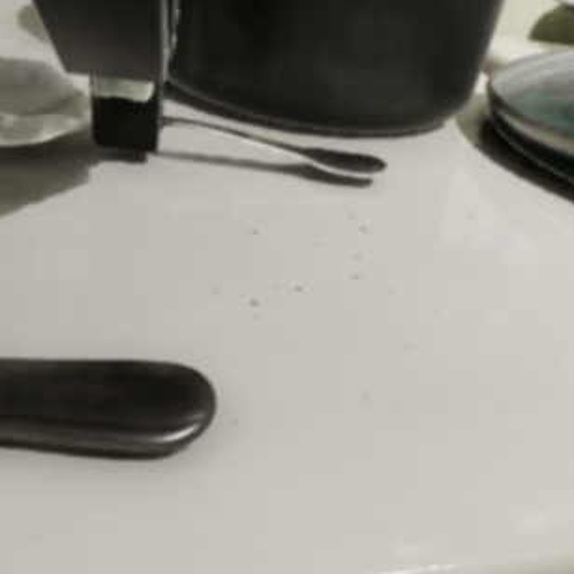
Please estimate how far the silver fork at [10, 130] lies from pixel [359, 248]. Use mm. Answer in JSON.
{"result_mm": 124}

For this image, determine the depth of pixel [377, 87]. Use mm. Answer in JSON.
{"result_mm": 256}

The silver fork at [10, 130] nearer to the lens than pixel [417, 119]? Answer in JSON.
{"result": true}

Which one is less deep in the scene, pixel [42, 293] or pixel [205, 556]? Answer in JSON.
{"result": "pixel [205, 556]"}

Give me the depth of pixel [302, 124]. Use mm. Answer in JSON.
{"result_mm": 270}

